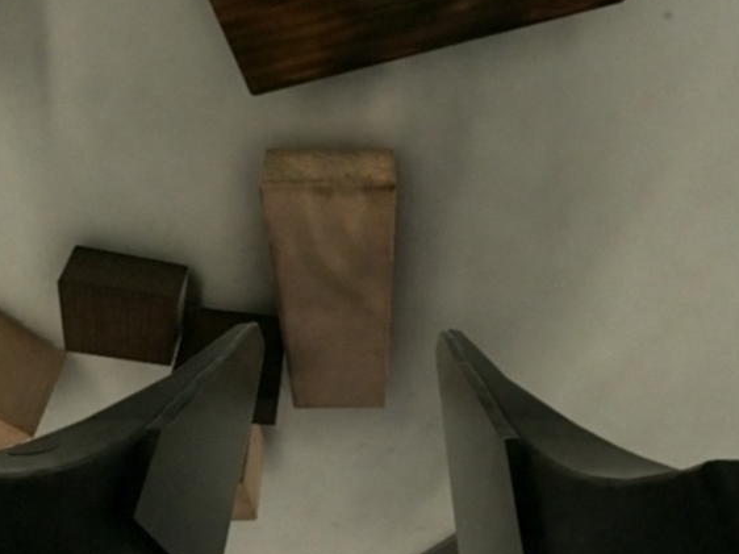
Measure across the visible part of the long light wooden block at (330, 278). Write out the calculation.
Physical size ≈ 3.0 cm
Endpoints: (273, 278), (391, 278)
Size in pixels = 391 − 273 = 118 px
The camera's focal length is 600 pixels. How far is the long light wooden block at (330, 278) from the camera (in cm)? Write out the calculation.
Depth = focal length × physical size / size in pixels = 600 × 3.0 / 118 = 15.3 cm
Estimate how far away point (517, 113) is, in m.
0.136
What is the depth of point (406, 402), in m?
0.220
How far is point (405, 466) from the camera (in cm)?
25.7
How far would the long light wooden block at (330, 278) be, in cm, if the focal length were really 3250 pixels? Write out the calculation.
Depth = focal length × physical size / size in pixels = 3250 × 3.0 / 118 = 82.6 cm
